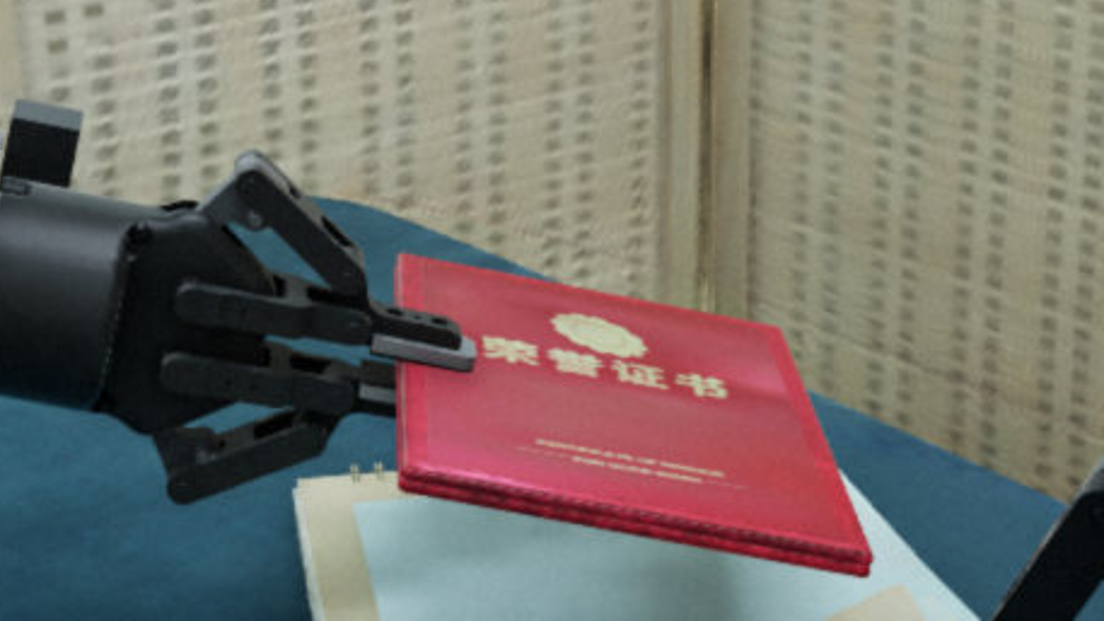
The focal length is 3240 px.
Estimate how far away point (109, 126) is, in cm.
170.2
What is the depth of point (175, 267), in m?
1.117
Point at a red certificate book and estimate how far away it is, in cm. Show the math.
Position in the image: (648, 416)
Edges: (396, 371), (830, 452)
Size in the image = √((830 − 396)² + (452 − 371)²) = 441 px
Physical size ≈ 15.7 cm
Depth = focal length × physical size / size in the image = 3240 × 15.7 / 441 = 115.3 cm
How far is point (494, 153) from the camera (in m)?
1.843
